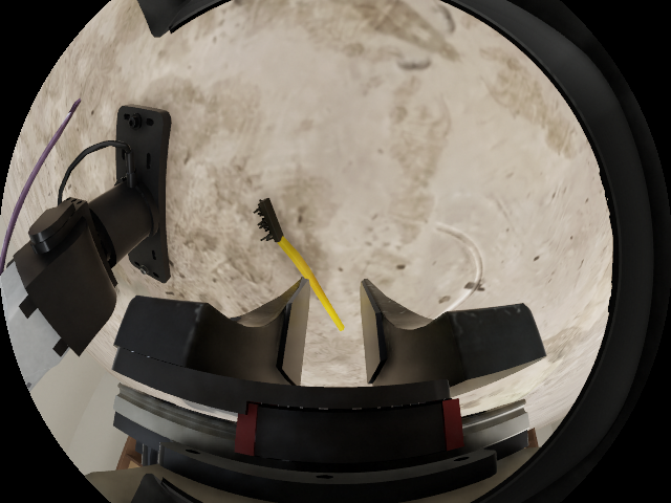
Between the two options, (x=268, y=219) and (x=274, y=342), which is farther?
(x=268, y=219)

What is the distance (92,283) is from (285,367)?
0.14 meters

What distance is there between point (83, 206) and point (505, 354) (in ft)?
0.73

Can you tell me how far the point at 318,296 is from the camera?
8.65 inches

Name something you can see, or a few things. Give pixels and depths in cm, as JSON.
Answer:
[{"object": "yellow handled brush", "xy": [284, 244], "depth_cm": 18.2}]

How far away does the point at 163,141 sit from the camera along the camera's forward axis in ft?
0.45

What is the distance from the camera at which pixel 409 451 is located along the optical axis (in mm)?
21

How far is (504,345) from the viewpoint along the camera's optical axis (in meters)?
0.03

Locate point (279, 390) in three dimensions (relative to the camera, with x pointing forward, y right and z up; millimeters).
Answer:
(26, -7, -18)

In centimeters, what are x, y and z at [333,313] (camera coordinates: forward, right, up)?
(23.5, -0.2, -6.5)

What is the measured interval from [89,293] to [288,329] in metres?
0.14

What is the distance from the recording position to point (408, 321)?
0.07 metres

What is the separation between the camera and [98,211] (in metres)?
0.11

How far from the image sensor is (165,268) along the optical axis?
0.22 m

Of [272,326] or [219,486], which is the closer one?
[219,486]

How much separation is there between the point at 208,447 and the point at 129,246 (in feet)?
0.67

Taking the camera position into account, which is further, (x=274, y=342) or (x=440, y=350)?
(x=274, y=342)

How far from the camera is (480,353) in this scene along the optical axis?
28mm
